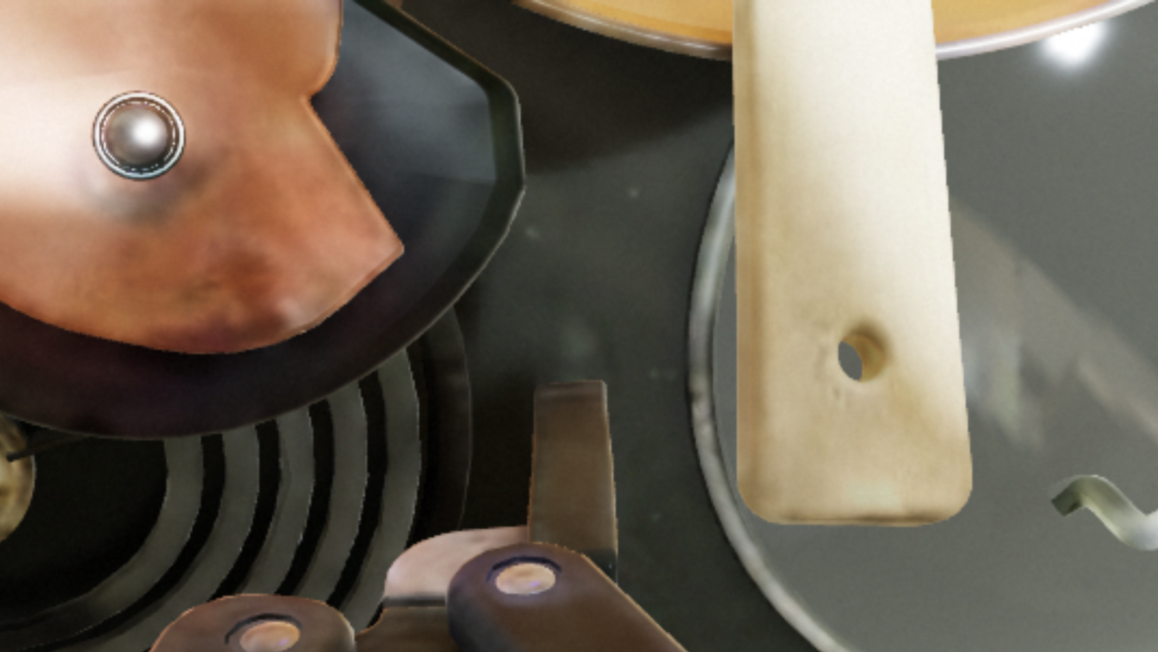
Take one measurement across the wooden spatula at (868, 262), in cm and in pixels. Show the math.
Physical size ≈ 2.6 cm
Endpoints: (737, 264), (952, 262)
Size in the image = √((952 - 737)² + (264 - 262)²) = 215 px
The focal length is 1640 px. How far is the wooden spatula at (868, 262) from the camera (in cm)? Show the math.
Distance from the camera = focal length × physical size / size in the image = 1640 × 2.6 / 215 = 19.8 cm
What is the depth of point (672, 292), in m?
0.38
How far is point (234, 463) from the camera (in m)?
0.36
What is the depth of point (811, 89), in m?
0.19
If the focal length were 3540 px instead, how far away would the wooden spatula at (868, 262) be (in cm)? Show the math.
Distance from the camera = focal length × physical size / size in the image = 3540 × 2.6 / 215 = 42.8 cm
